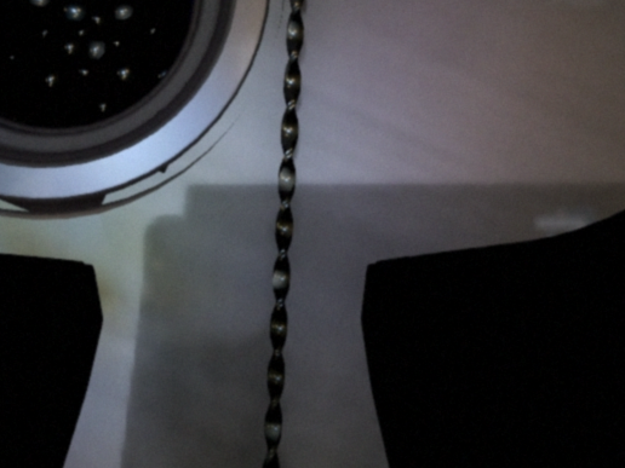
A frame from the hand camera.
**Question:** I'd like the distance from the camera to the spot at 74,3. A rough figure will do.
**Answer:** I'd say 22 cm.

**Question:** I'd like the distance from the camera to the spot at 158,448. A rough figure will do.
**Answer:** I'd say 17 cm.

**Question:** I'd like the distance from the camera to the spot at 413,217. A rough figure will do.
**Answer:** I'd say 17 cm.

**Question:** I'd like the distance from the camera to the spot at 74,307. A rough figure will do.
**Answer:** I'd say 9 cm.

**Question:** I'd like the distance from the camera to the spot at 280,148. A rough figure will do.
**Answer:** I'd say 17 cm.

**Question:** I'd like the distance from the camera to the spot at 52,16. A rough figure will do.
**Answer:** I'd say 22 cm.

